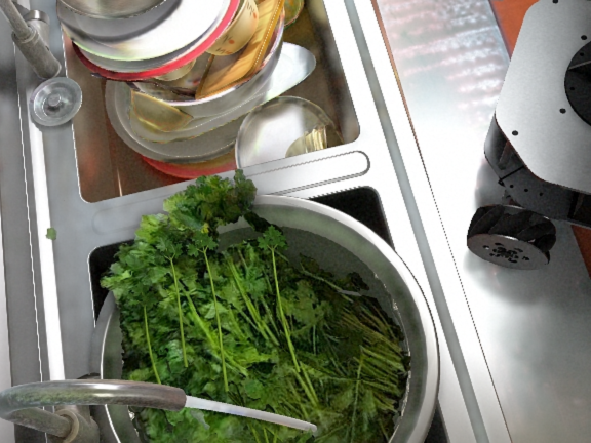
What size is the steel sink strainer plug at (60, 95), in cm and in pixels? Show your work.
True size ≈ 8.6 cm
Endpoints: (35, 121), (75, 82)
Apparent size = √((75 − 35)² + (121 − 82)²) = 56 px
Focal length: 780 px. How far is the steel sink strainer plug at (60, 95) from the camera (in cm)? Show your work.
Distance from the camera = focal length × true size ÷ apparent size = 780 × 8.6 ÷ 56 = 119.8 cm
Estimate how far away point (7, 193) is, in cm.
107.1
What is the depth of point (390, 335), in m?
1.02
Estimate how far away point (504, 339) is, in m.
1.77
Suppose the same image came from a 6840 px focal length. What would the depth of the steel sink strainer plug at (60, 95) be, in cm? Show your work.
Distance from the camera = focal length × true size ÷ apparent size = 6840 × 8.6 ÷ 56 = 1050.4 cm
